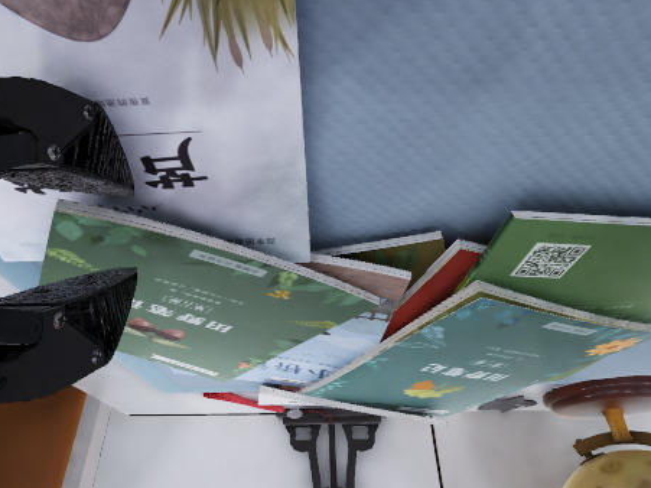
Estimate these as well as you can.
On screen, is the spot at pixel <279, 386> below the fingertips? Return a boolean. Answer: True.
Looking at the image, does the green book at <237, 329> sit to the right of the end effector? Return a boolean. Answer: True
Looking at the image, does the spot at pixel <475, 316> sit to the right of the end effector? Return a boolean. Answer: True
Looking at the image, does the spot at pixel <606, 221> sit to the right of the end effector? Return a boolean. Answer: True
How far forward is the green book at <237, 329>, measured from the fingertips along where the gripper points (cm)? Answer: 10.1 cm.
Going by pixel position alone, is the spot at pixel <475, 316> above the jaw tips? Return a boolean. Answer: False.
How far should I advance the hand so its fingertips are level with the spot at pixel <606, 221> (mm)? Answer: 19 mm.
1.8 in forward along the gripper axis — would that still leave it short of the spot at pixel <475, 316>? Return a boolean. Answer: True
